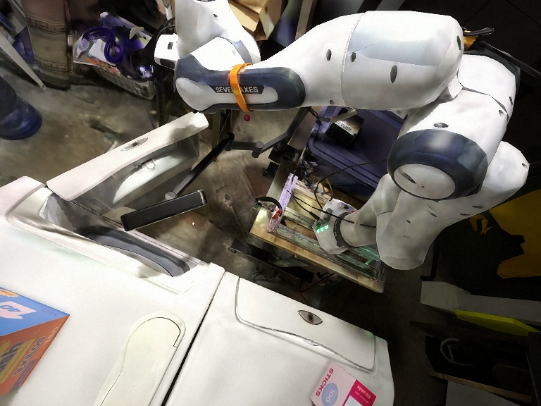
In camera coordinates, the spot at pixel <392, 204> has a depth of 56.0 cm.
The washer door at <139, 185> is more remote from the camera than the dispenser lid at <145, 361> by 24.3 cm.
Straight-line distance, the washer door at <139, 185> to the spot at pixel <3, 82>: 117.1 cm.
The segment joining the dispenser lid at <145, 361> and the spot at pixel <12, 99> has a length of 163.7 cm.
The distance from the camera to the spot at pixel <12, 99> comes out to 126.8 cm.
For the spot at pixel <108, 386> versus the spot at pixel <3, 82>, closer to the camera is the spot at pixel <108, 386>.
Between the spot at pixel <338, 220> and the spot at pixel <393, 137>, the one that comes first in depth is the spot at pixel <338, 220>.
